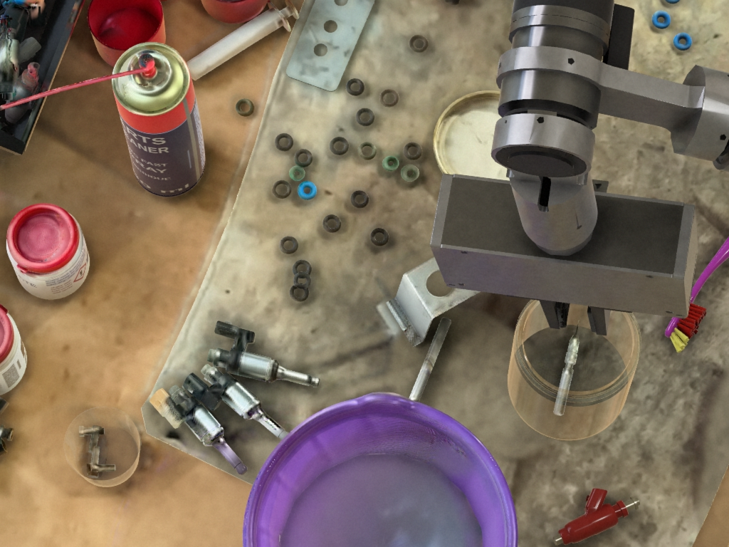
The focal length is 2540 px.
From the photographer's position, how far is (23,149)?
5.892 feet

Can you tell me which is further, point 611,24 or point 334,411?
point 334,411

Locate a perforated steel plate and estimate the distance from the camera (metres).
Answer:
(354, 12), 1.894 metres

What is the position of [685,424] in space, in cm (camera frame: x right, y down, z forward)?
(22.7, 10.7, 179.3)

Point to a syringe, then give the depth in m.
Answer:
(247, 32), 1.878 m

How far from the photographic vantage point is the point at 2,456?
178.9 centimetres

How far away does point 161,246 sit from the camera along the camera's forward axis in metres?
1.840

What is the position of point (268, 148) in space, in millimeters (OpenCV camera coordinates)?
(-71, -92, 1864)

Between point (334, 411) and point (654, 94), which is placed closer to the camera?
point (654, 94)

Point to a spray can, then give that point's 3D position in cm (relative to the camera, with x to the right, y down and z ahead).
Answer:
(176, 155), at (-13.2, -8.2, 177.6)

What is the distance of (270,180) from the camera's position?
185.5cm

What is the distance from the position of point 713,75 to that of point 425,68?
0.611 meters

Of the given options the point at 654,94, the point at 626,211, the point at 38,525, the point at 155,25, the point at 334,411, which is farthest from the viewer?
the point at 155,25

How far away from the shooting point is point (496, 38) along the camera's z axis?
74.47 inches

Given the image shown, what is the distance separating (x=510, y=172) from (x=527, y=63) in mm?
71

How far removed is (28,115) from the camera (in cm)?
182.8

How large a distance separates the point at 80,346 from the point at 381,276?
22.2cm

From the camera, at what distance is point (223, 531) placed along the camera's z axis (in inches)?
69.70

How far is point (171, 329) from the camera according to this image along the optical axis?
5.969 ft

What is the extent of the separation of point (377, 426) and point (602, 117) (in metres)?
0.333

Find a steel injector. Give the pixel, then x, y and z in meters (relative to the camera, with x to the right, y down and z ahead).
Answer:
(252, 367), at (-0.079, 0.066, 1.791)
